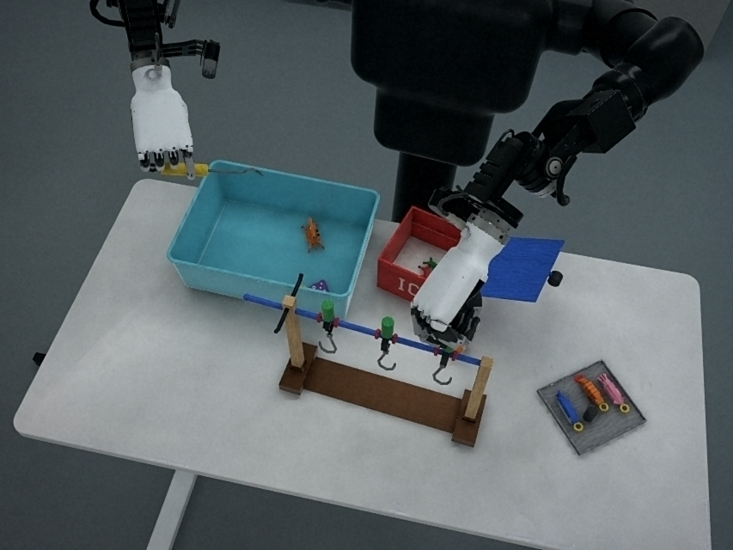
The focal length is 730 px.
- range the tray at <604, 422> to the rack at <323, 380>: 0.45 metres.
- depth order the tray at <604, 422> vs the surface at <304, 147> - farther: The surface at <304, 147>.
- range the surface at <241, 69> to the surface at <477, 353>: 1.82 metres.
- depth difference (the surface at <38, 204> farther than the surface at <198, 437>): 1.18 metres.
